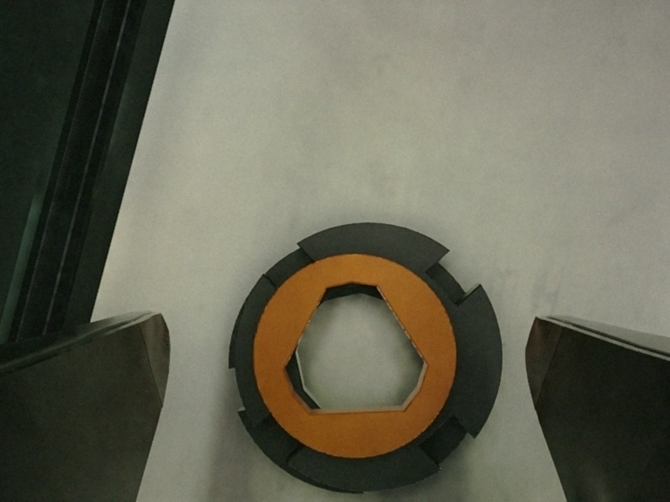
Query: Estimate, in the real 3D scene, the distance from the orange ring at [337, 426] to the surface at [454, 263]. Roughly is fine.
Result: 2 inches
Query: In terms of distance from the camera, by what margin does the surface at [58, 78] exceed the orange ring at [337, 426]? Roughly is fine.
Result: 1 inch
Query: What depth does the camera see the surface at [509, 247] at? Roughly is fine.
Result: 7 inches
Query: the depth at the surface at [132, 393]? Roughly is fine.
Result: 4 inches
